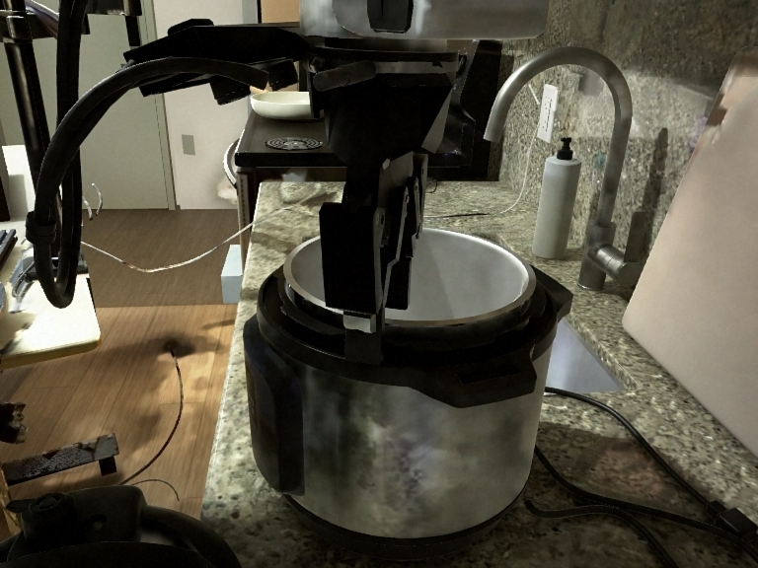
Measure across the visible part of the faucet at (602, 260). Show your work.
Real size ~ 10.9 cm
Endpoints: (596, 291), (609, 225)
Size in the image = sqrt((609 - 596)**2 + (291 - 225)**2) = 67 px
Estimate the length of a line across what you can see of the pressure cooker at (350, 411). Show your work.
Real size ~ 21.7 cm
Endpoints: (248, 411), (540, 412)
Size in the image = sqrt((540 - 248)**2 + (412 - 411)**2) = 292 px
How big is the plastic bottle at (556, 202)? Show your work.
Real size ~ 21.2 cm
Endpoints: (547, 259), (567, 137)
Size in the image = sqrt((567 - 547)**2 + (259 - 137)**2) = 124 px
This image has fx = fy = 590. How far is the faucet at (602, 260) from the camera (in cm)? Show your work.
Depth = focal length * real size / size in the image = 590 * 10.9 / 67 = 96.0 cm
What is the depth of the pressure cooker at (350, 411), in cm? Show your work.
Depth = focal length * real size / size in the image = 590 * 21.7 / 292 = 43.8 cm
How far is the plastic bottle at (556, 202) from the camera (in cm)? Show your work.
Depth = focal length * real size / size in the image = 590 * 21.2 / 124 = 100.9 cm
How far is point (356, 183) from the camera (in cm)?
29.9
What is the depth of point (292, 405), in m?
0.405
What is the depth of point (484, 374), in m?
0.371
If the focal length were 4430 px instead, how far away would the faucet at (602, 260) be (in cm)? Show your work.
Depth = focal length * real size / size in the image = 4430 * 10.9 / 67 = 720.7 cm
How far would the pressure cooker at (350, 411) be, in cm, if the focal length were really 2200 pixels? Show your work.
Depth = focal length * real size / size in the image = 2200 * 21.7 / 292 = 163.5 cm
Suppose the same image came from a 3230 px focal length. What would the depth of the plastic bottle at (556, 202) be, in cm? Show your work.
Depth = focal length * real size / size in the image = 3230 * 21.2 / 124 = 552.2 cm
